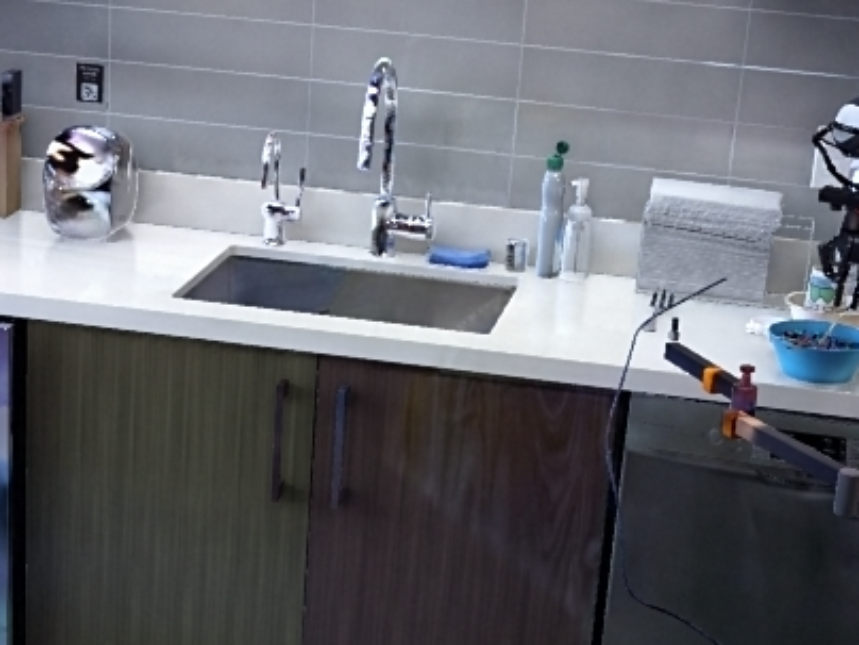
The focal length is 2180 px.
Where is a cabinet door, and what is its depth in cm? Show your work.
Position in the image: (439, 571)
Edge pixels: (308, 551), (596, 584)
Span in the image = √((596 − 308)² + (584 − 551)²) = 290 px
Physical span ≈ 50.7 cm
Distance from the camera = focal length × physical span / span in the image = 2180 × 50.7 / 290 = 381.1 cm
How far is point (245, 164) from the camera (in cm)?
422.5
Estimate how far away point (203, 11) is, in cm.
414.1
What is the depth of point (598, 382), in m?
3.60
